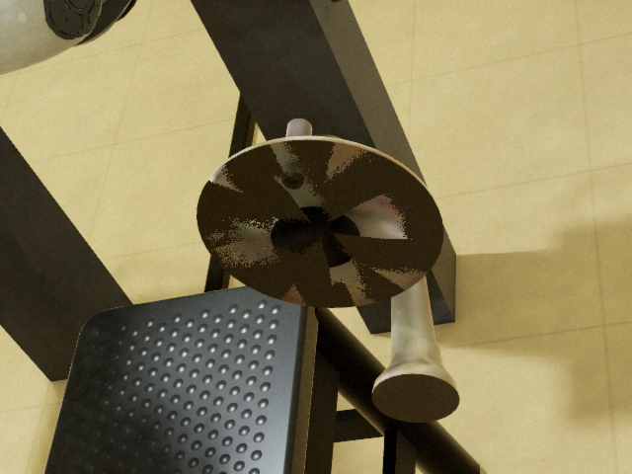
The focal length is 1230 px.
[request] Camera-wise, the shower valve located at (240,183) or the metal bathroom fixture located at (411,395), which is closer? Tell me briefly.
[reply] The shower valve, by the look of it.
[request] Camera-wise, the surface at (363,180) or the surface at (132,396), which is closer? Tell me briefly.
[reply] The surface at (363,180), by the look of it.
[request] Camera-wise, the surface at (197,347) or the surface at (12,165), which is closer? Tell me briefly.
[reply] The surface at (197,347), by the look of it.
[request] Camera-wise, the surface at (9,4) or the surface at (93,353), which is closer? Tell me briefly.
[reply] The surface at (9,4), by the look of it.
